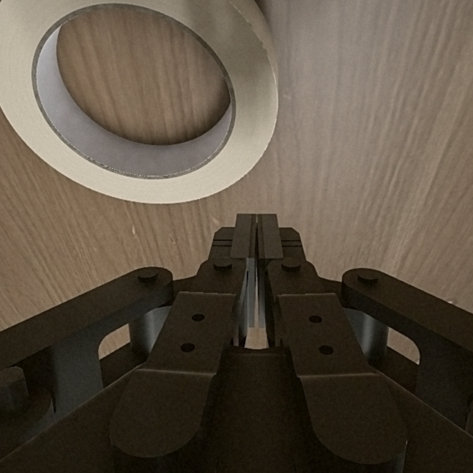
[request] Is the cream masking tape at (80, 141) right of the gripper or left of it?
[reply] left
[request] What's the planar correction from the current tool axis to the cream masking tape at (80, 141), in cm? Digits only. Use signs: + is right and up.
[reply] (-8.2, 2.2)
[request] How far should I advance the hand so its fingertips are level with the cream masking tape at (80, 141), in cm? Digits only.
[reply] 6.3
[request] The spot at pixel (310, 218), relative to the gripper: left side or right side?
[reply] right
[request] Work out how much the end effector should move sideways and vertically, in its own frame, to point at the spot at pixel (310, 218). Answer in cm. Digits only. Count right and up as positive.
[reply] (3.1, -3.1)
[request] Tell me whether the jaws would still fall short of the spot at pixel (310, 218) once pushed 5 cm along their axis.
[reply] Yes
